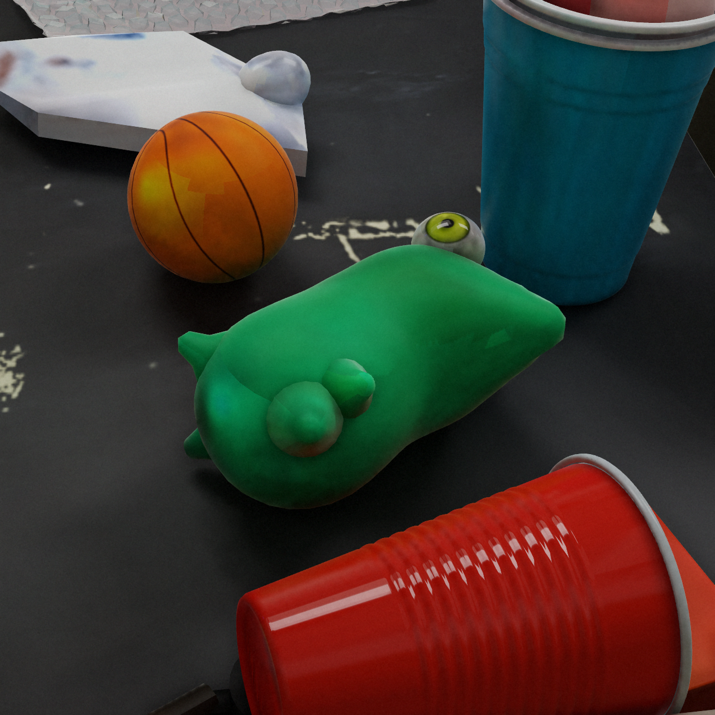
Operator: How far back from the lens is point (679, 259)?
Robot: 53.0 cm
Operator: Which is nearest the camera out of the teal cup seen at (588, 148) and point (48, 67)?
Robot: the teal cup seen at (588, 148)
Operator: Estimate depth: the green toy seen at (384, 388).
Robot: 38.0 cm
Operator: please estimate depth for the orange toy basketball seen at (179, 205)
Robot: 44.8 cm
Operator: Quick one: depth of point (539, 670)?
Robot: 30.7 cm
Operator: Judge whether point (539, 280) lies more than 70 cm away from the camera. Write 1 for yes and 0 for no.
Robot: 0
